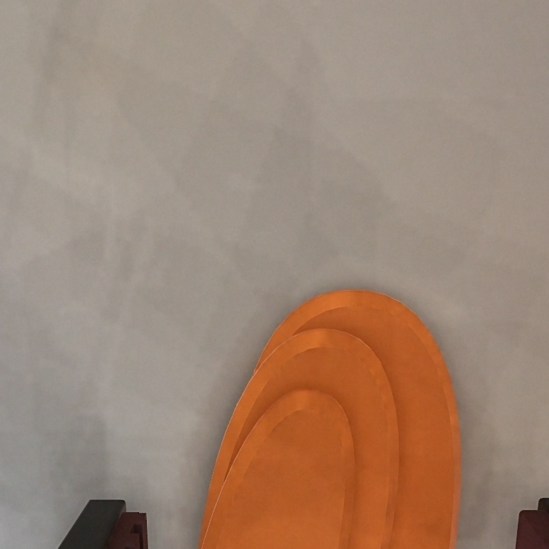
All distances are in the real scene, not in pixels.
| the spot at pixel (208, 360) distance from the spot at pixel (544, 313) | 0.05 metres. |
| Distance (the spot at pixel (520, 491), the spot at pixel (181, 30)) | 0.08 metres. |
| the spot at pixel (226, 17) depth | 0.07 metres. |
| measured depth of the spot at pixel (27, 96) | 0.07 metres. |
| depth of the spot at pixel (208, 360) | 0.08 metres. |
